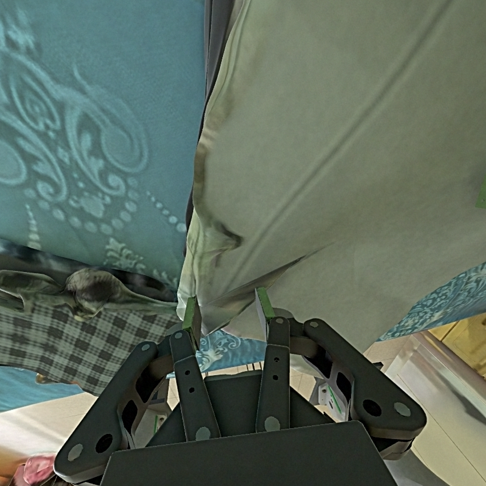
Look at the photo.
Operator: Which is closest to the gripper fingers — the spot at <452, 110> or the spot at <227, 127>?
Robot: the spot at <227, 127>
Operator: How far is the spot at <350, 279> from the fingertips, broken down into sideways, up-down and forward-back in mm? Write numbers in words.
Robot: right one hundred twenty-one millimetres, up four millimetres and forward twenty-one millimetres
